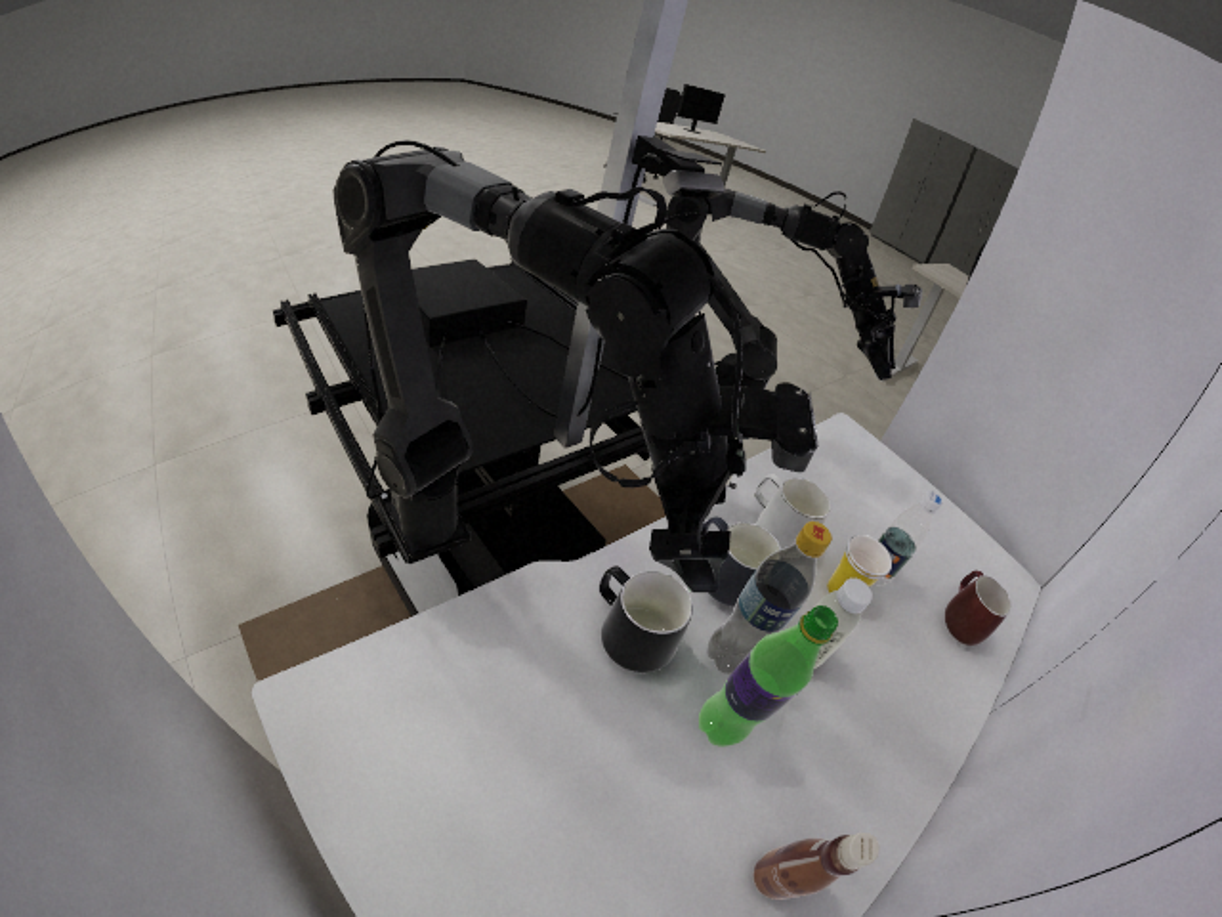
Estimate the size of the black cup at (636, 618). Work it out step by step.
True size: about 9.6 cm
Edge pixels: (605, 618), (690, 618)
Apparent size = 690 - 605 = 85 px
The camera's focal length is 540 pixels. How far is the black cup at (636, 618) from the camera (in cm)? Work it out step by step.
Depth = focal length * true size / apparent size = 540 * 9.6 / 85 = 61.0 cm
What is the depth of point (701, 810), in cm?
48.2
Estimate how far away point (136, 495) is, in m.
1.32
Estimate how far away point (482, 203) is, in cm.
33.0
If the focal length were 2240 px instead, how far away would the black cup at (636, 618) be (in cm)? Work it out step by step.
Depth = focal length * true size / apparent size = 2240 * 9.6 / 85 = 253.0 cm
